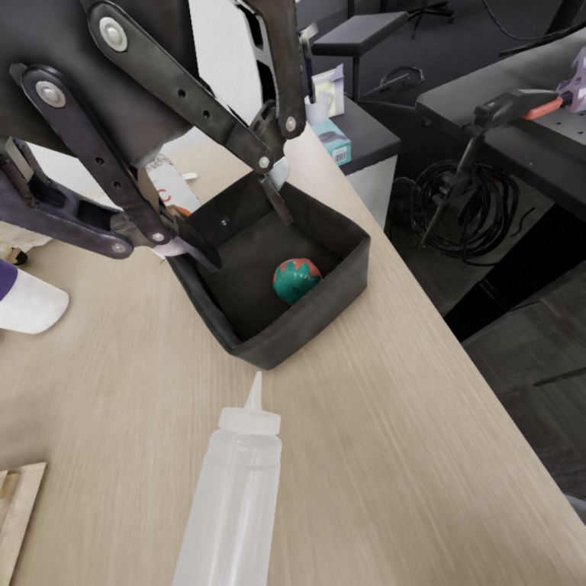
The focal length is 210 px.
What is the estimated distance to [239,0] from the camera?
0.068 metres

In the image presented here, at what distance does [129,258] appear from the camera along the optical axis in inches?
13.00

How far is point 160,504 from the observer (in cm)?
16.7

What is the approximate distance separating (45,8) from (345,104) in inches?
36.78

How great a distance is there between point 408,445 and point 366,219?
0.220 metres

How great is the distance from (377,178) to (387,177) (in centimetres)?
3.8

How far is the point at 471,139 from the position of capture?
0.884ft

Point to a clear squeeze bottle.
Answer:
(238,473)

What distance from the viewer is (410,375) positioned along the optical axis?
0.168 metres

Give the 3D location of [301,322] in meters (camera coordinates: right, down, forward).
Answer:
(0.006, 0.022, 0.163)

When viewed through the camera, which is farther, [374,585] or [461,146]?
[461,146]

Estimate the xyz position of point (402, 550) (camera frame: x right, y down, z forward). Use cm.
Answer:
(6.4, 15.2, 12.7)

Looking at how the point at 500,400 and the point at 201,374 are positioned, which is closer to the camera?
the point at 201,374

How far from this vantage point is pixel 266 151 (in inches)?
3.95

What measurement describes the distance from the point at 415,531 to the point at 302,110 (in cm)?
23.6

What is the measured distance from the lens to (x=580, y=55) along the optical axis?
9.14 inches

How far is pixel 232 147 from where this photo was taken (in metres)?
0.094

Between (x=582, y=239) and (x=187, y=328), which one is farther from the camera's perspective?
(x=582, y=239)
